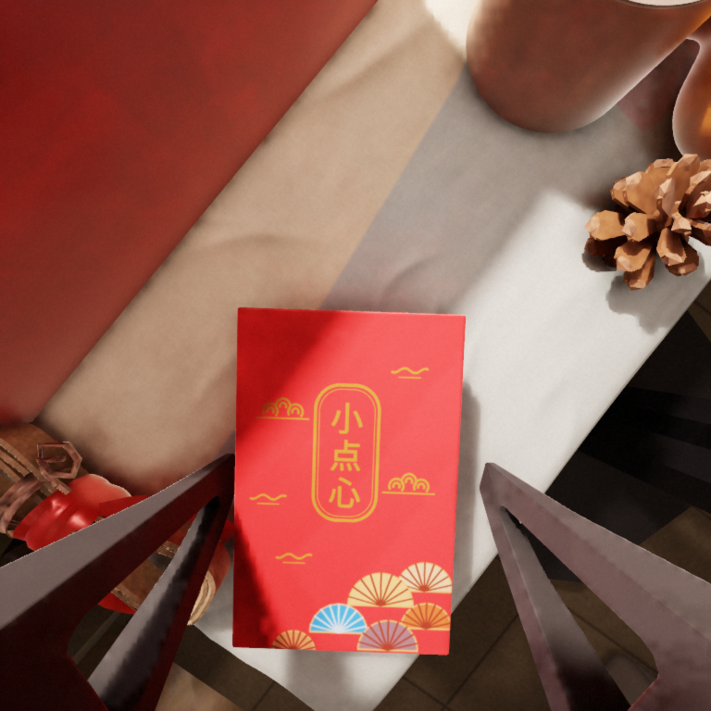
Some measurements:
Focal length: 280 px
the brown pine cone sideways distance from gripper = Right: 10.9 cm
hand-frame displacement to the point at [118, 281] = Left: 10.4 cm, up: 6.7 cm and forward: 3.6 cm
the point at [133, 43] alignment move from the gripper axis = Left: 5.9 cm and up: 13.0 cm
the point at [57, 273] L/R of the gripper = Left
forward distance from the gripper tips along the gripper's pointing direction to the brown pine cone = 3.9 cm
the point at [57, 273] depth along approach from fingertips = 1.3 cm
